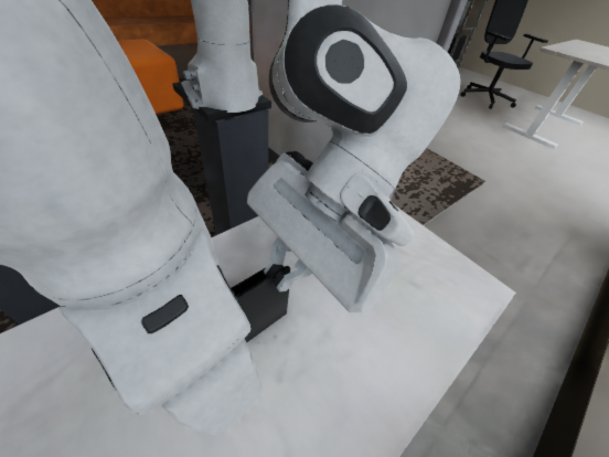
[request] Looking at this photo, what's the depth of the surface at (417, 16), in inches? Round it.
[reply] Approximately 29 in.
[request] Looking at this photo, what's the depth of the surface at (232, 181), in inches? Round it.
[reply] Approximately 31 in.
[request] Looking at this photo, what's the depth of the surface at (177, 348), in inches? Round it.
[reply] Approximately 6 in.
[request] Looking at this photo, what's the depth of the surface at (346, 206), in inches? Round it.
[reply] Approximately 11 in.
[request] Looking at this photo, what's the depth of the surface at (587, 352), in inches? Round it.
[reply] Approximately 47 in.
